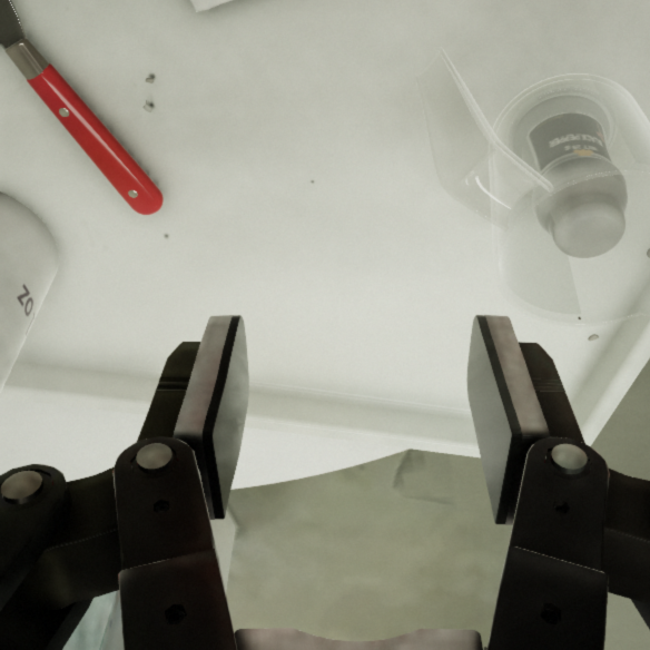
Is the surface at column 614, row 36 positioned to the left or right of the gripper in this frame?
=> Right
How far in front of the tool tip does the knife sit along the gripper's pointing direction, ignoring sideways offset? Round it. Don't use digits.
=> Twenty centimetres
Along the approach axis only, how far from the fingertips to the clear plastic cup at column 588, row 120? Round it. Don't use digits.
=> Fifteen centimetres
